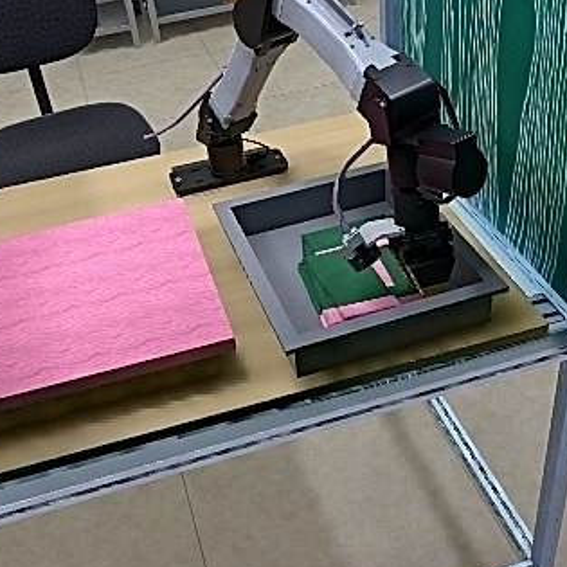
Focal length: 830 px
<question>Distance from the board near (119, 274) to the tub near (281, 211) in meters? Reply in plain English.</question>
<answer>I'd say 0.285 m.</answer>
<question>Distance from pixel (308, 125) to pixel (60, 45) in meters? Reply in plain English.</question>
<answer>I'd say 1.032 m.</answer>
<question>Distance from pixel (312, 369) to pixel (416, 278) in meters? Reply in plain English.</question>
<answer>I'd say 0.172 m.</answer>
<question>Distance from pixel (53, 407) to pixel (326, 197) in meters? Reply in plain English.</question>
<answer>I'd say 0.528 m.</answer>
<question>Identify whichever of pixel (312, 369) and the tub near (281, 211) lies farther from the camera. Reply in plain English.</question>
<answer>I'd go with the tub near (281, 211).</answer>
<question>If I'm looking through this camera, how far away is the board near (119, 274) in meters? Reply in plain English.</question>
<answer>It's 1.117 m away.</answer>
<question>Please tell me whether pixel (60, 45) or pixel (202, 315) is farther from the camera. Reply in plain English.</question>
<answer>Pixel (60, 45) sits farther back.</answer>
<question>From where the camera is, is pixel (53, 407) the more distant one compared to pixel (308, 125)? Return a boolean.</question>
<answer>False</answer>
